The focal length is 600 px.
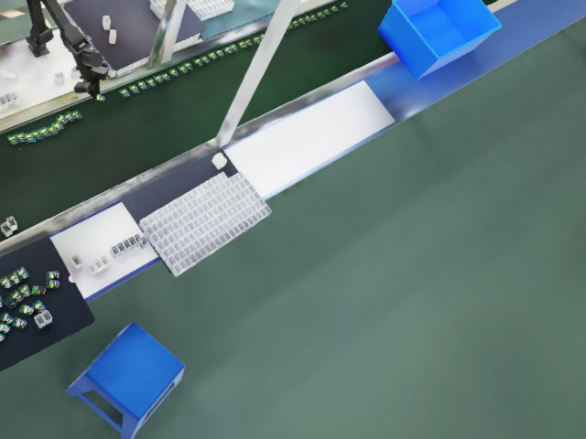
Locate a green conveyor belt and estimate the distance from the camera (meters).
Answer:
[78, 171], 2.405 meters

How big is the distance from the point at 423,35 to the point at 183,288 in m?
1.918

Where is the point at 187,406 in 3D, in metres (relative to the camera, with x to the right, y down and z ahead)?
(-0.512, 0.907, 2.912)

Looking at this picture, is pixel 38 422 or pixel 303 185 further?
pixel 303 185

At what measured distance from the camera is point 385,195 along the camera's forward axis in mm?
3824

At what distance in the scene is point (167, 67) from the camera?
2.737m

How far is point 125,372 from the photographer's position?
2.426 meters

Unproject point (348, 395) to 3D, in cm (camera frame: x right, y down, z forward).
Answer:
(29.5, 93.8, 322.3)

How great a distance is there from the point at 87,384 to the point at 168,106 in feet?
4.052

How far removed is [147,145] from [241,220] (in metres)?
0.519

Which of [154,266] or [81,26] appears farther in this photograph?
[154,266]

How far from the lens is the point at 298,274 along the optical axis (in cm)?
339.6

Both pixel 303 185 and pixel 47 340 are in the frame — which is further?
pixel 303 185

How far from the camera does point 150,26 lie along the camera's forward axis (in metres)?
2.709

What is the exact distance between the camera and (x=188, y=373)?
2.973 m

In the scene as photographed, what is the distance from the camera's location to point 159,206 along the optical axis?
8.028 feet

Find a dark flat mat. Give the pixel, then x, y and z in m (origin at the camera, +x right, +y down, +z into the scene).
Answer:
(6, 355), at (-0.980, 0.466, 2.041)

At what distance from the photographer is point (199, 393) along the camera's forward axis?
2955 millimetres

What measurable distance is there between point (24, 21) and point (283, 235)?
1921 millimetres
